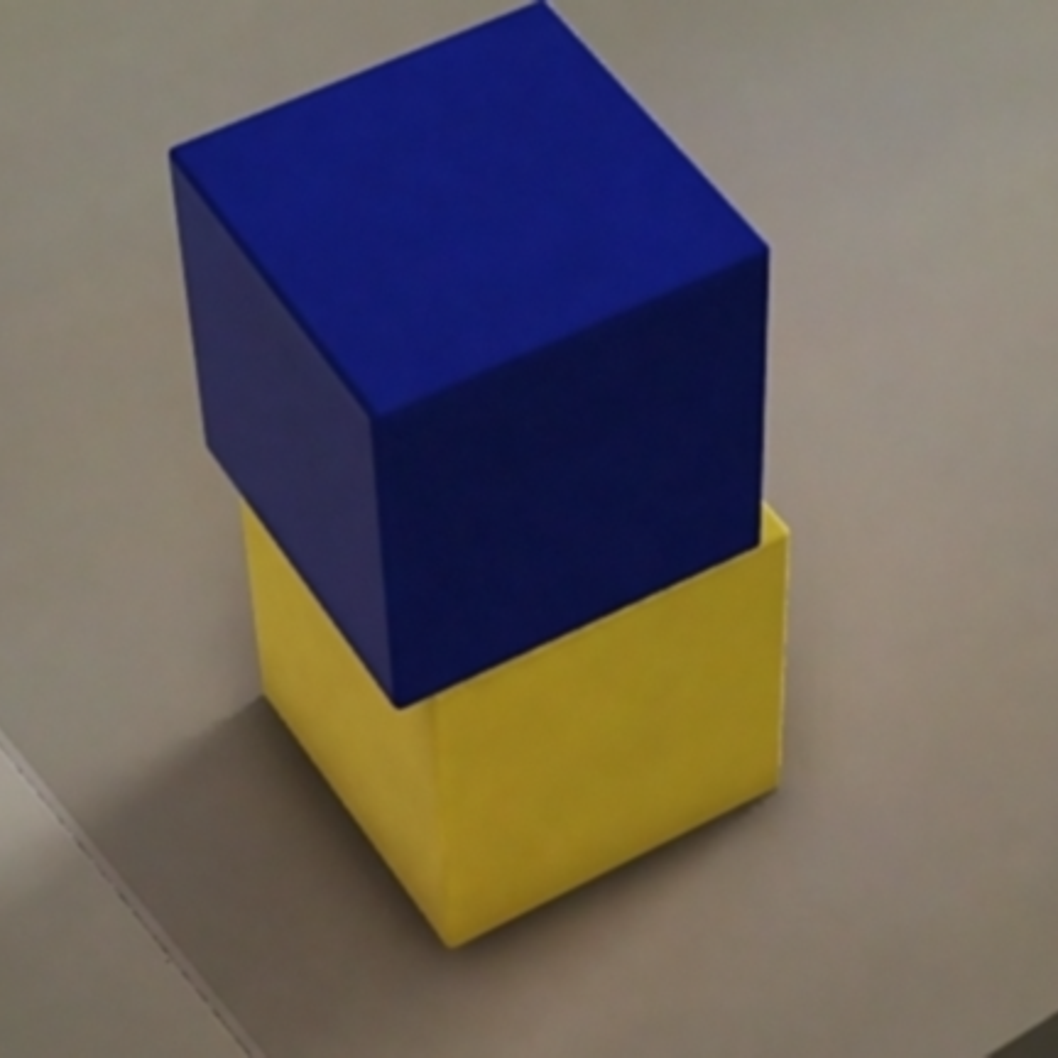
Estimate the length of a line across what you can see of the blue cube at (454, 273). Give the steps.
True size ≈ 8.3 cm
Edges: (362, 71), (609, 614)
Apparent size = √((609 - 362)² + (614 - 71)²) = 597 px
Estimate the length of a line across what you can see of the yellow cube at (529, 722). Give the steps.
True size ≈ 7.8 cm
Edges: (284, 720), (780, 725)
Apparent size = √((780 - 284)² + (725 - 720)²) = 496 px
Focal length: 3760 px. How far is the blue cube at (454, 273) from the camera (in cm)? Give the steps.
Depth = focal length × true size / apparent size = 3760 × 8.3 / 597 = 52.3 cm
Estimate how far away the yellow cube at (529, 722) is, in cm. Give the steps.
Depth = focal length × true size / apparent size = 3760 × 7.8 / 496 = 59.1 cm
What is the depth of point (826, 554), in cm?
61.7
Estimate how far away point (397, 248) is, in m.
0.497
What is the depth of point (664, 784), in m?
0.567
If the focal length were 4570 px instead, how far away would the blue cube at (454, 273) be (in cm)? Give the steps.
Depth = focal length × true size / apparent size = 4570 × 8.3 / 597 = 63.5 cm
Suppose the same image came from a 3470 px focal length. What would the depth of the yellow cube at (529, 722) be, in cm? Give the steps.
Depth = focal length × true size / apparent size = 3470 × 7.8 / 496 = 54.6 cm
